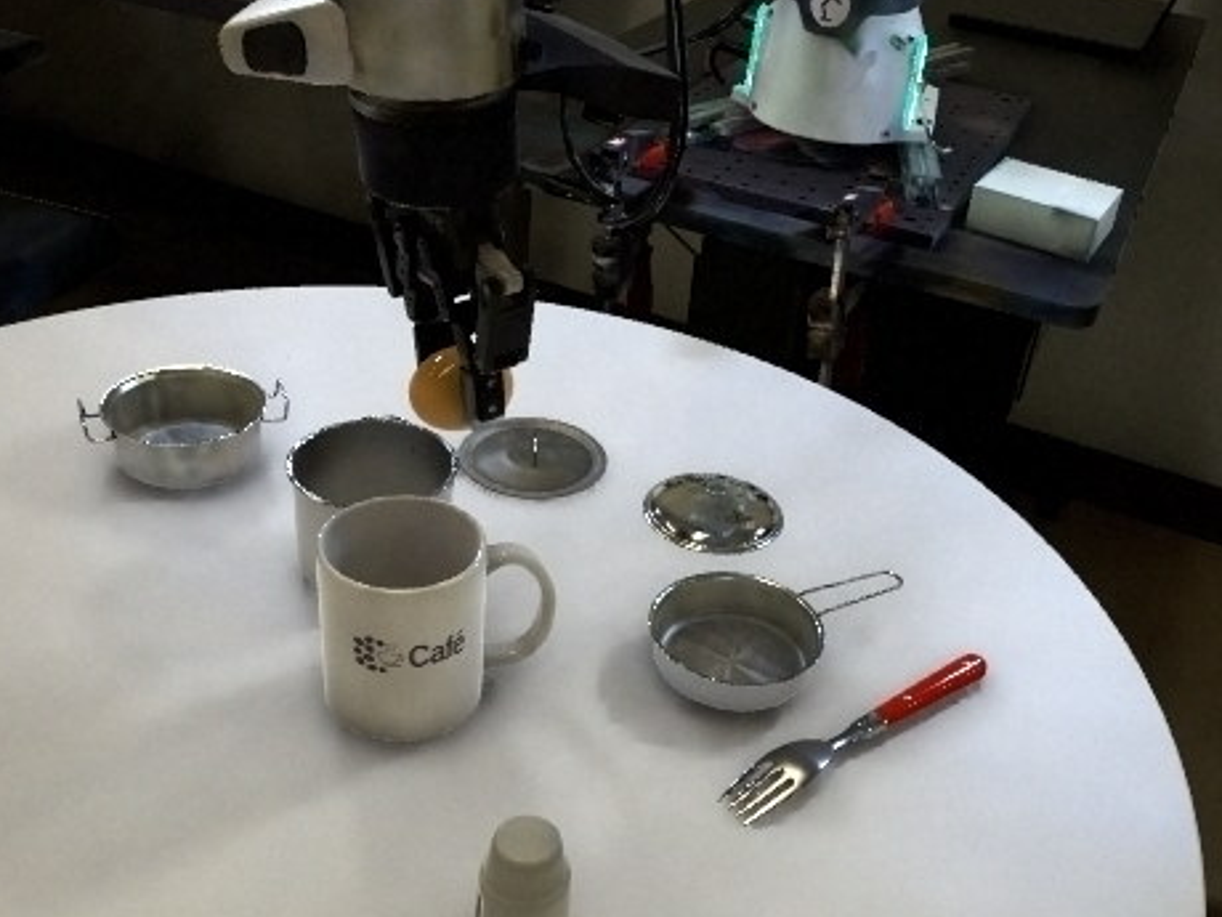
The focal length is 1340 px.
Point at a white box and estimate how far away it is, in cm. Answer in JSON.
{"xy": [1029, 213], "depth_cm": 109.0}
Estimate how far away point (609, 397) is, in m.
0.992
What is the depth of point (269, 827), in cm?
62.6
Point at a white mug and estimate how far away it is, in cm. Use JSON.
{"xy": [421, 583], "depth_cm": 71.8}
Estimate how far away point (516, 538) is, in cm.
83.4
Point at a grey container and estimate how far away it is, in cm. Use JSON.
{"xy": [514, 881], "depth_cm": 53.8}
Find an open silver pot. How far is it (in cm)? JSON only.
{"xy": [179, 410], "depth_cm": 89.6}
